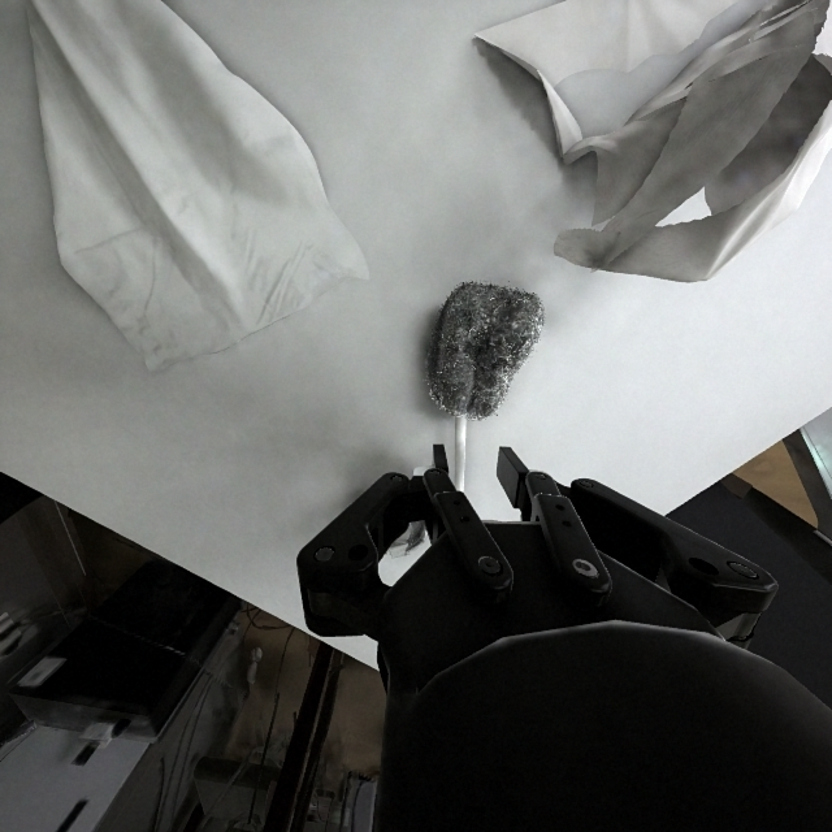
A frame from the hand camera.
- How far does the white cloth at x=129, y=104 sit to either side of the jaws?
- Left by 0.220 metres
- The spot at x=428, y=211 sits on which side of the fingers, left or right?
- Left
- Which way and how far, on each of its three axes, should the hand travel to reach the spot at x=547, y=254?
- Right by 0.060 metres, up by 0.136 metres, forward by 0.061 metres
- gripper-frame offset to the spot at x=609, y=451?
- Right by 0.145 metres, down by 0.026 metres, forward by 0.071 metres
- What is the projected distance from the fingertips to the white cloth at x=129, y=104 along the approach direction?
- Roughly 0.050 metres
